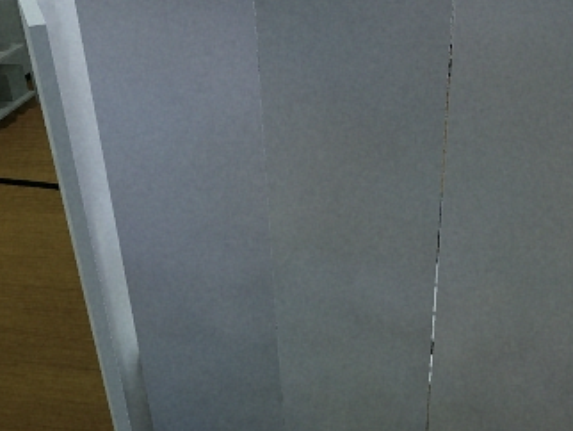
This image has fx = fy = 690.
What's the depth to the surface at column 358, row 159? Around 1.55m
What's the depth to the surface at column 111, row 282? Around 1.90m
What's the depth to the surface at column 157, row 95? Around 1.56m
